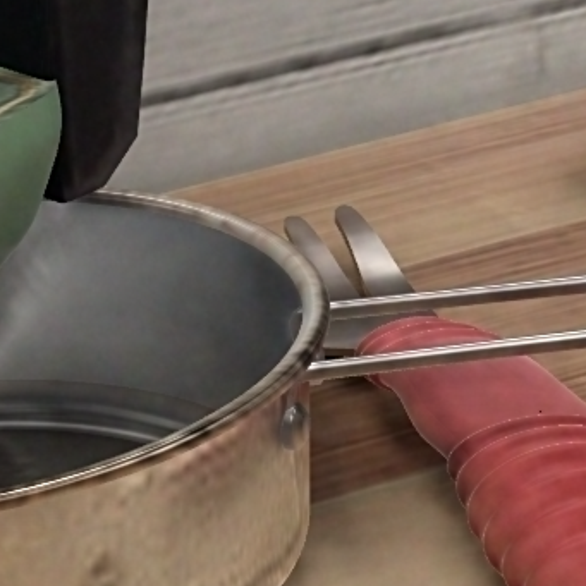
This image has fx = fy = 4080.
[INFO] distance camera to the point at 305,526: 45 cm
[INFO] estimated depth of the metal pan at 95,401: 49 cm
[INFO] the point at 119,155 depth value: 45 cm
